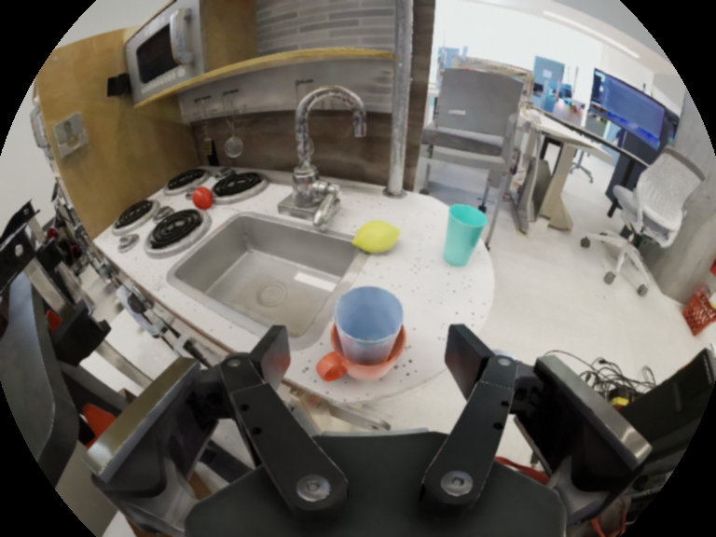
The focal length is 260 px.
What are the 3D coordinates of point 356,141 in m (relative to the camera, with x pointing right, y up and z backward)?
(-0.003, 0.233, -0.435)

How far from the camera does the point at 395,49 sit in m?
0.274

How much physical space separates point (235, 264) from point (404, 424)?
0.626 metres

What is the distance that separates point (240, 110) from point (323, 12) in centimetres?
27.3

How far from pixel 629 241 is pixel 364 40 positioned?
1925mm

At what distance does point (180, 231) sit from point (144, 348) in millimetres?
840

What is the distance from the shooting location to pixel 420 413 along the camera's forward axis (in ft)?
2.217

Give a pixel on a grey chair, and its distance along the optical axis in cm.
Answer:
(462, 125), 82.7 cm

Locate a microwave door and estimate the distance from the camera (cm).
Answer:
(154, 58), 27.1 cm

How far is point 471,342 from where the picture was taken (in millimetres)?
98

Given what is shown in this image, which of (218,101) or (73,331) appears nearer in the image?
(73,331)

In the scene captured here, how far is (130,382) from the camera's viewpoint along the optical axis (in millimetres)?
657

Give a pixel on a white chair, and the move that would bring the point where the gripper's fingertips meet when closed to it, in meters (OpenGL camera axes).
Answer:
[643,215], offset (1.606, 0.334, -0.651)

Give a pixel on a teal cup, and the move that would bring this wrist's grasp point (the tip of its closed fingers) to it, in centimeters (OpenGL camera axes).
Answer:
[458, 241], offset (11.1, 6.8, -14.9)

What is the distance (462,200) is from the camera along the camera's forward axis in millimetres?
1639

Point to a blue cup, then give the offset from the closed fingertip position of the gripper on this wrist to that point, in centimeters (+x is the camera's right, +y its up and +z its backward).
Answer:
(371, 327), offset (0.7, -1.5, -8.8)

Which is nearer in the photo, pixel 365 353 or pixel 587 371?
pixel 365 353

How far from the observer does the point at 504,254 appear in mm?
1220

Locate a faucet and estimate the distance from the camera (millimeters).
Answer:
[299,126], 305 millimeters

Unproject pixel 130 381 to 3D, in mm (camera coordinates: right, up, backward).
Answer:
(-882, -440, -660)

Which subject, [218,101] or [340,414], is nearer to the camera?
[340,414]

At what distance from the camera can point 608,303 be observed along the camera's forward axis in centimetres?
94.3

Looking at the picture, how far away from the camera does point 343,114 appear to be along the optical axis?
40.7 cm
